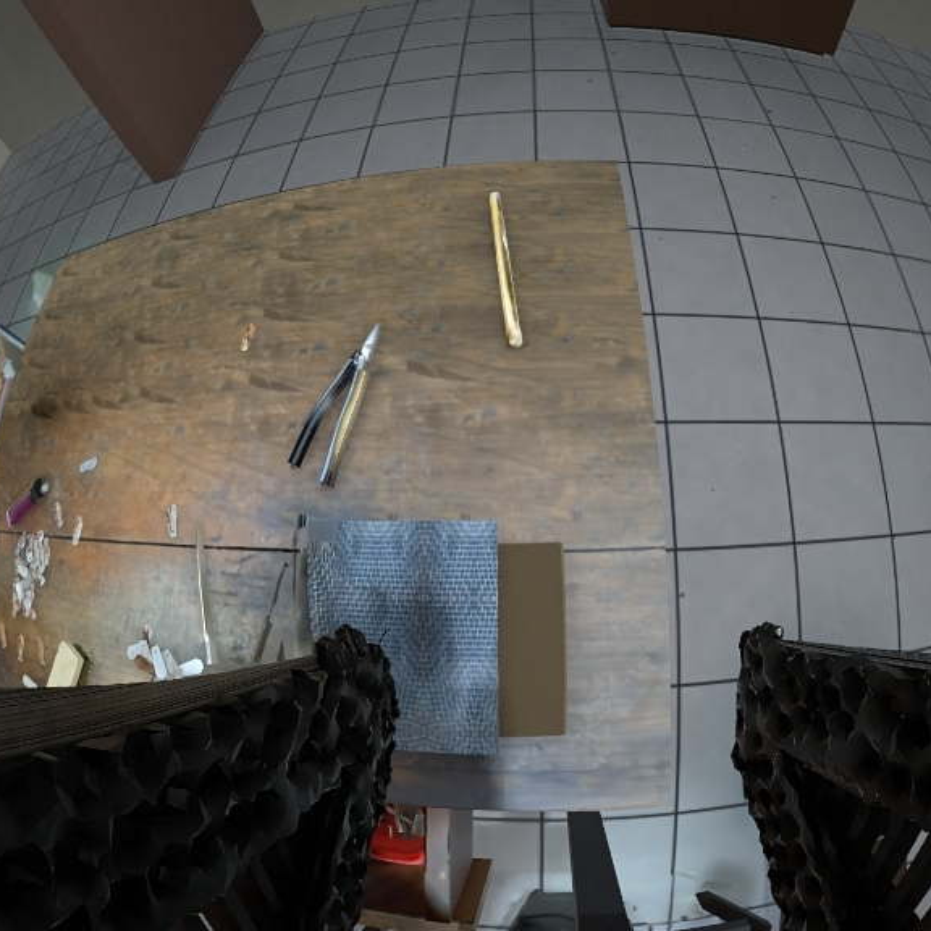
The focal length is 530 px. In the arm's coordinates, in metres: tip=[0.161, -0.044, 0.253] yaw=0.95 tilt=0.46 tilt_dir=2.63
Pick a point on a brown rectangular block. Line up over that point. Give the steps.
Brown rectangular block: at (521, 590)
Spot straight below the gripper: (553, 635)
Gap right in the picture ≈ -0.019 m
Gap up in the picture ≈ 0.028 m
Picture right, in the arm's axes = (cos(yaw), sin(yaw)) = (cos(0.95), sin(0.95)) = (0.582, 0.813)
Picture up, in the arm's axes = (-sin(yaw), cos(yaw)) = (-0.813, 0.582)
Move = gap right × picture right + gap up × picture up = -0.019 × (0.582, 0.813) + 0.028 × (-0.813, 0.582) = (-0.034, 0.001) m
New position = tip + move = (0.161, -0.044) + (-0.034, 0.001) = (0.127, -0.043) m
Length of the move = √((-0.034)² + 0.001²) = 0.034 m
Already lined up (within 0.02 m)? 0.034 ≥ 0.02, so no
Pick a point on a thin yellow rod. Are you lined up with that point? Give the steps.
Thin yellow rod: at (501, 252)
Spot straight below the gripper: (553, 635)
Gap right in the picture ≈ -0.037 m
Gap up in the picture ≈ 0.299 m
Picture right, in the arm's axes = (cos(yaw), sin(yaw)) = (cos(0.95), sin(0.95)) = (0.582, 0.813)
Picture up, in the arm's axes = (-sin(yaw), cos(yaw)) = (-0.813, 0.582)
Move = gap right × picture right + gap up × picture up = -0.037 × (0.582, 0.813) + 0.299 × (-0.813, 0.582) = (-0.265, 0.144) m
New position = tip + move = (0.161, -0.044) + (-0.265, 0.144) = (-0.104, 0.100) m
Length of the move = √((-0.265)² + 0.144²) = 0.302 m
Lined up (within 0.02 m)? 0.302 ≥ 0.02, so no
